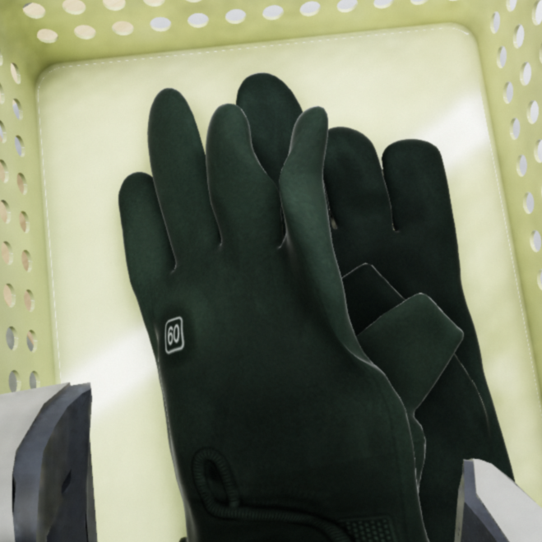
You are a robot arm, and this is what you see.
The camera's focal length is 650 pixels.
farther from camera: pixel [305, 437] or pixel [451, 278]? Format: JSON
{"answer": "pixel [451, 278]"}
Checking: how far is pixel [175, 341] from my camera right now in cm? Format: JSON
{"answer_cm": 22.0}
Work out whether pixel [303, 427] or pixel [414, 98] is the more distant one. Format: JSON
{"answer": "pixel [414, 98]"}
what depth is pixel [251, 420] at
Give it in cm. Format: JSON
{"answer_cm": 20.6}
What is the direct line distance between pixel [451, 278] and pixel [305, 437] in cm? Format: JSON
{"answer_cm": 9.1}
